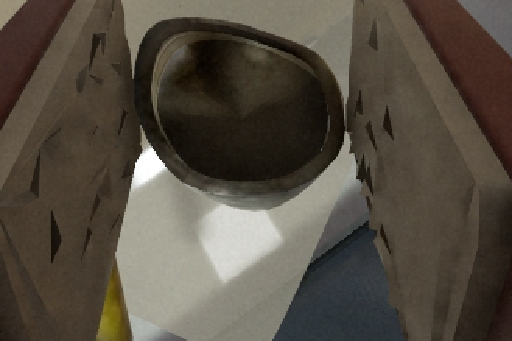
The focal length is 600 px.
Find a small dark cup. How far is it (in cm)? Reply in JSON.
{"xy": [235, 103], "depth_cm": 7.7}
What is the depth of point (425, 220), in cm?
4.1
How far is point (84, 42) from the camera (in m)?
0.050
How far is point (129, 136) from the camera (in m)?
0.067
